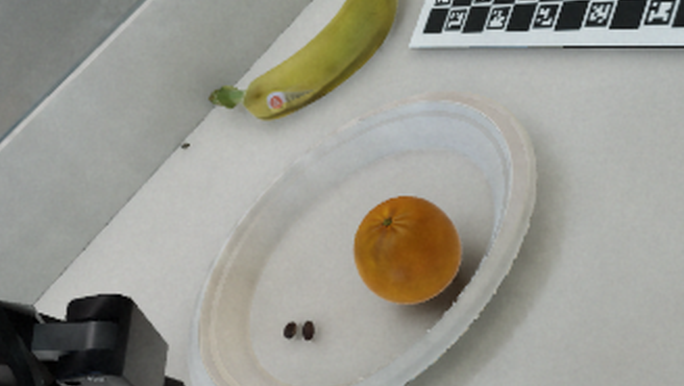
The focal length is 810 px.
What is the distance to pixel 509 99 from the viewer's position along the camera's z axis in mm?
470

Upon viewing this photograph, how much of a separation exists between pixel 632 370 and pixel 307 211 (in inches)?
10.15

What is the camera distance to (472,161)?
448mm

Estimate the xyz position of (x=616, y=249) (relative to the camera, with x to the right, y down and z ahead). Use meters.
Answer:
(0.122, 0.025, 0.347)

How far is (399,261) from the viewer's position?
36.9cm

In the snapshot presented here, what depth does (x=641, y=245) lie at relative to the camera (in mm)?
340

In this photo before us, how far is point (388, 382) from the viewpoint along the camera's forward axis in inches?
13.80

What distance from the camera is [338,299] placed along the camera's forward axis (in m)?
0.438

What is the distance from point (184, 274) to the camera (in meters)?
0.559

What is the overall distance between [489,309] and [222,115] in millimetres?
394

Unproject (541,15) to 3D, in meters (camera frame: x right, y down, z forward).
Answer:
(0.124, -0.110, 0.489)

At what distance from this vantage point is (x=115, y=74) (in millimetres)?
674
